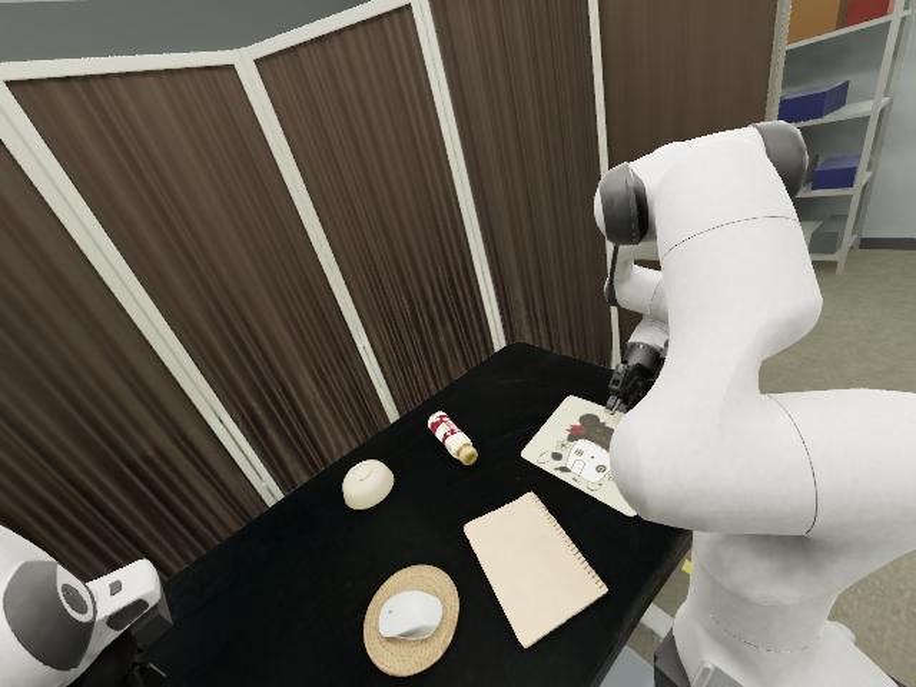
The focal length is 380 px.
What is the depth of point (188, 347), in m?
1.126
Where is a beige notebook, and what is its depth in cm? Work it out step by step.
Location: (500, 540)
Endpoints: (493, 511), (566, 619)
Size in the image = √((566 - 493)² + (619 - 511)²) = 130 px
Actual size ≈ 21.0 cm
Depth = focal length · actual size / size in the image = 380 · 21.0 / 130 = 61.4 cm
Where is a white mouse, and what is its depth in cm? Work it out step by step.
Location: (410, 608)
Endpoints: (379, 615), (442, 615)
Size in the image = 442 - 379 = 63 px
Actual size ≈ 10.1 cm
Depth = focal length · actual size / size in the image = 380 · 10.1 / 63 = 60.9 cm
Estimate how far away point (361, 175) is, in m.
1.245
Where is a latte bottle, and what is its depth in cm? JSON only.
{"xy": [441, 421], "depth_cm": 93.2}
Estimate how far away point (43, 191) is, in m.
0.871
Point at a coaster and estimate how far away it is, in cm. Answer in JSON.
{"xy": [391, 660], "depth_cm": 55.2}
